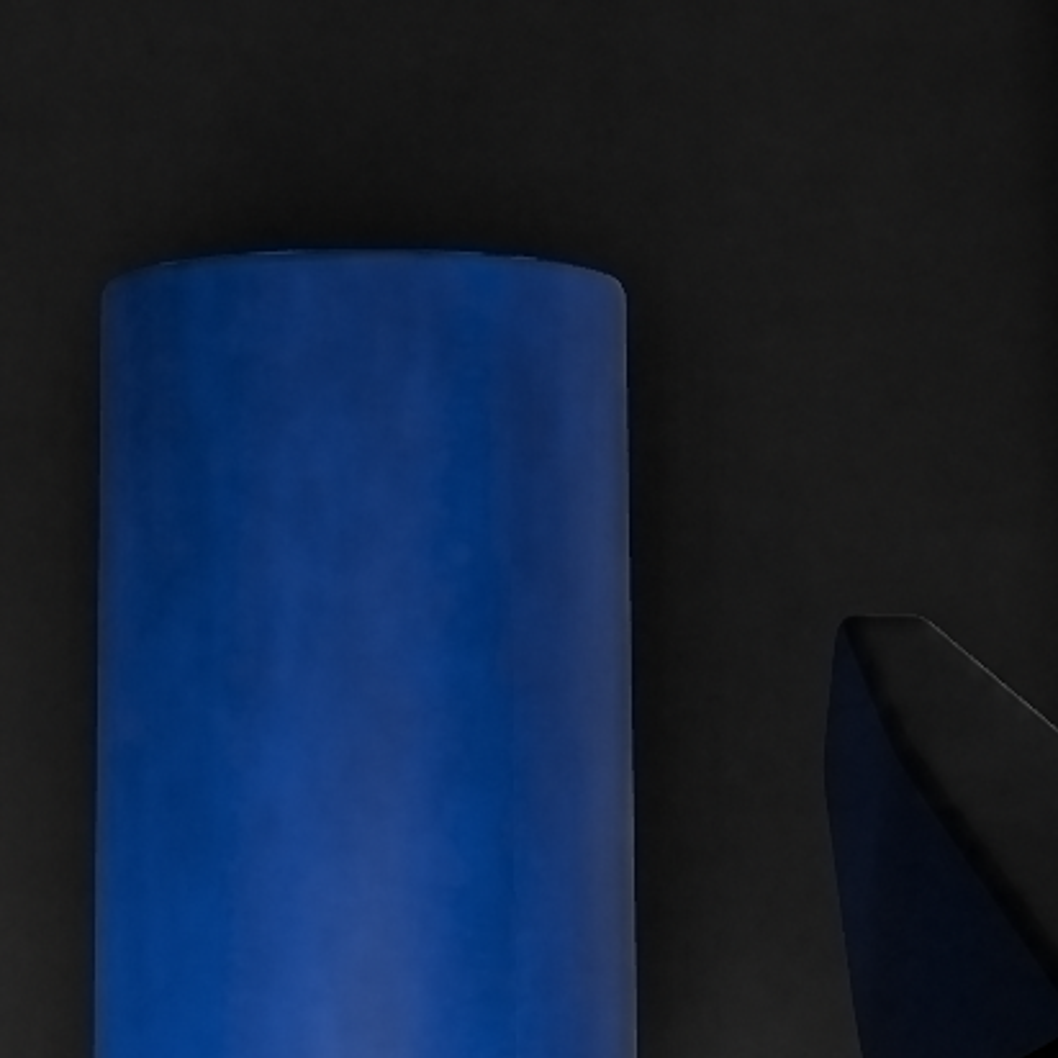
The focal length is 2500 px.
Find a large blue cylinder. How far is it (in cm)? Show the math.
Location: (294, 730)
Opposite edges: (97, 731), (631, 731)
Size in pixels = 631 - 97 = 534 px
Actual size ≈ 3.2 cm
Depth = focal length × actual size / size in pixels = 2500 × 3.2 / 534 = 15.0 cm
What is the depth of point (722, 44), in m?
0.178
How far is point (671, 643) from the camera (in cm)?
17.3
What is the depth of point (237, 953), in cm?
14.0
